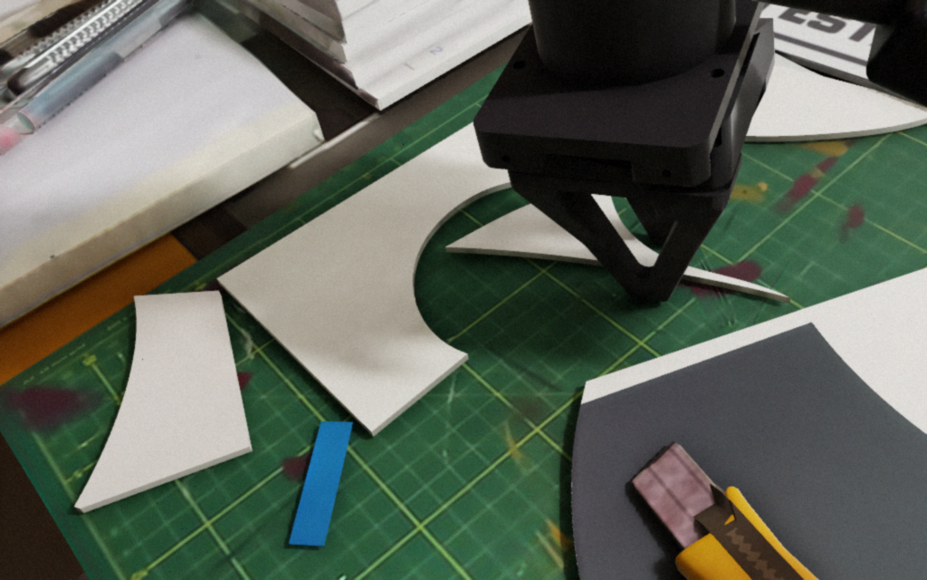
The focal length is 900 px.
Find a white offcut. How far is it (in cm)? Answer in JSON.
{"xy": [187, 337], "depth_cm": 34.0}
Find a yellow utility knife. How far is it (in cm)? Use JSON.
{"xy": [721, 550], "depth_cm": 24.9}
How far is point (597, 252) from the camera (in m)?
0.309
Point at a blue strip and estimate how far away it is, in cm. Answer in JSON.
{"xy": [311, 534], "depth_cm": 28.2}
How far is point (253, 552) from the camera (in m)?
0.284
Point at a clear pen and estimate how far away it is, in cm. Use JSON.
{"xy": [129, 41], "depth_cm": 44.4}
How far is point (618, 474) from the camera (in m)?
0.279
